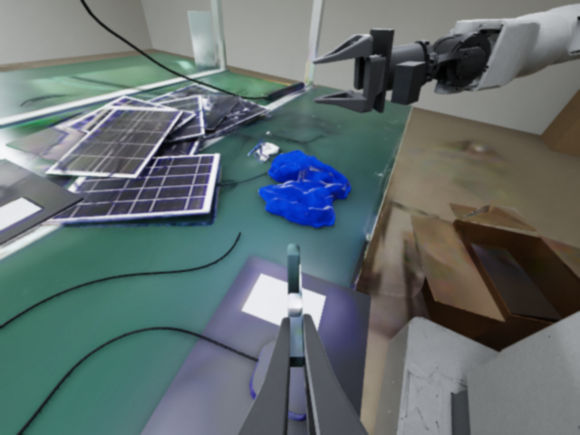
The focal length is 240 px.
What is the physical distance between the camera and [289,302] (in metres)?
0.096

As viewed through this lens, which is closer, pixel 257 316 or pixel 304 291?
pixel 257 316

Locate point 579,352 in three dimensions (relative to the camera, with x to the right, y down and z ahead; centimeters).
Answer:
(44.6, 20.9, 36.3)

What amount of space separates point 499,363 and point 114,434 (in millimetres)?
680

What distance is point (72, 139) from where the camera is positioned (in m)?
0.513

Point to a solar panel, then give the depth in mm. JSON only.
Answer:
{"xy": [135, 142], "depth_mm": 469}

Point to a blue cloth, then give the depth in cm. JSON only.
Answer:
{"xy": [294, 198], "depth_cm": 39.6}

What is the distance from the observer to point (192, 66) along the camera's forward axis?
109.2 centimetres

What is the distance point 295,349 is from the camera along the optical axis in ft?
0.313

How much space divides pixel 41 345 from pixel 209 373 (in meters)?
0.167

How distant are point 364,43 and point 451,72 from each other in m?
0.146

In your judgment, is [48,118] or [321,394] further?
[48,118]

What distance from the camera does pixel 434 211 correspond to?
165.1 cm

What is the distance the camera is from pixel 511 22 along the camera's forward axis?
33.5 centimetres

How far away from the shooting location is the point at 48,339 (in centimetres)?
23.1

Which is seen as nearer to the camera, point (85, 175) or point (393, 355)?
point (85, 175)

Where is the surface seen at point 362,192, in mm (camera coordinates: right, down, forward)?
(142, -49, 464)

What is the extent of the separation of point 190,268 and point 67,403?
0.496ft

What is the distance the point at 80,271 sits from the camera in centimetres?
28.8
